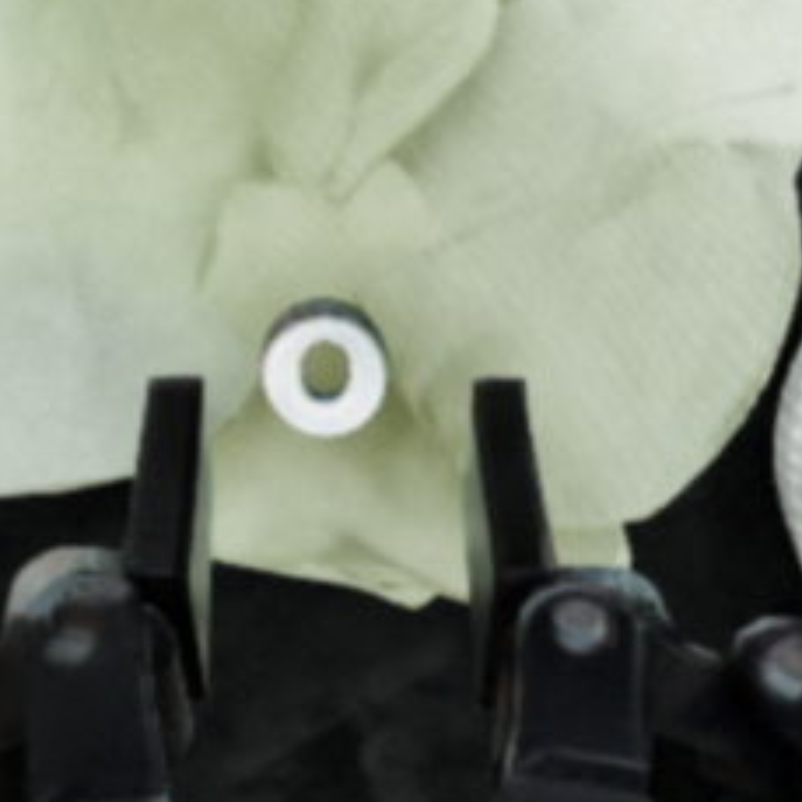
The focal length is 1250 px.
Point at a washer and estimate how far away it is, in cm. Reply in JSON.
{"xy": [369, 397], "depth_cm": 19.7}
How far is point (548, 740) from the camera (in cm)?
11.1
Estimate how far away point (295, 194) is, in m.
0.207
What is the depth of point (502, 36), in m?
0.205
